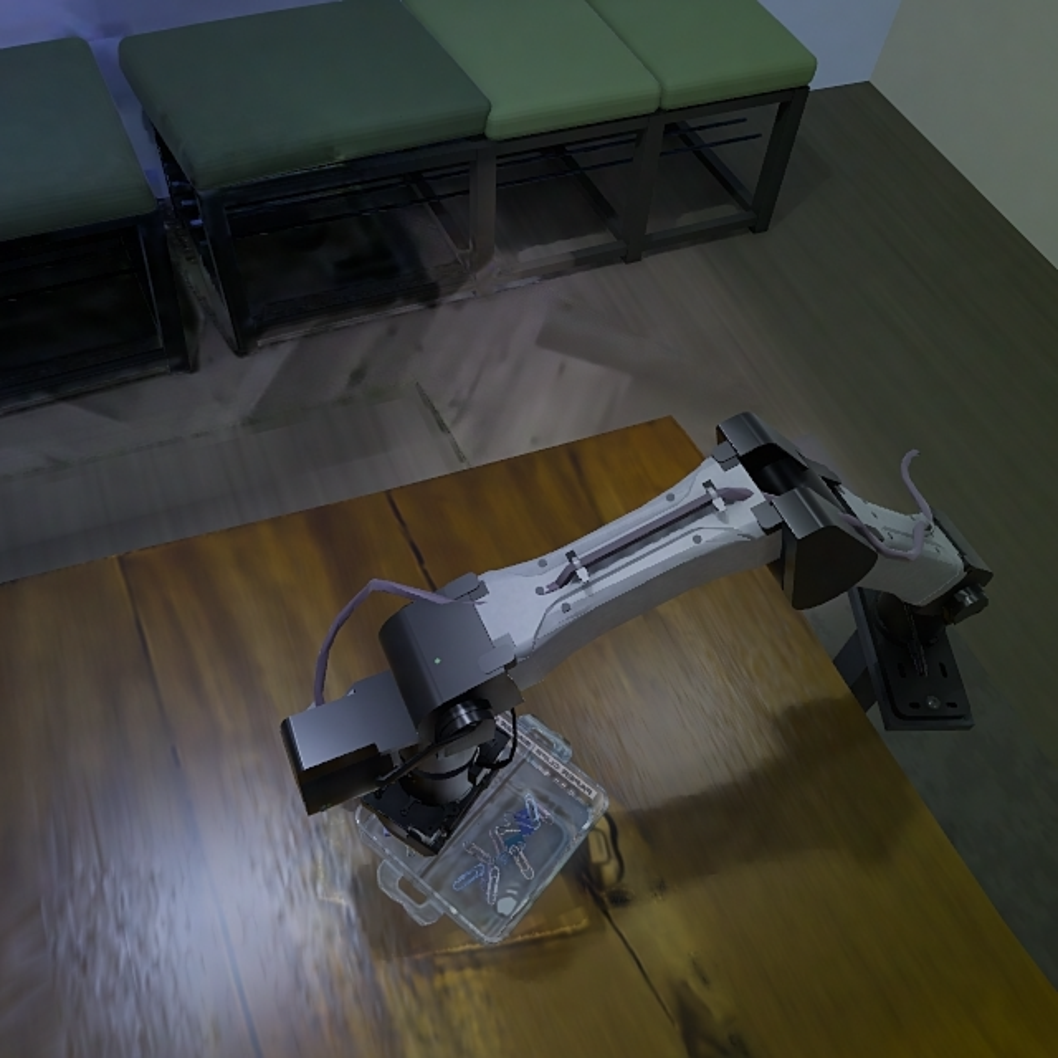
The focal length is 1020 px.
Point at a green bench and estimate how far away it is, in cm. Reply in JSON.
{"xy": [318, 131], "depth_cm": 179.4}
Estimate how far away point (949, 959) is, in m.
0.801
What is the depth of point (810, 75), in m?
2.143
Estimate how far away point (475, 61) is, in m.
1.973
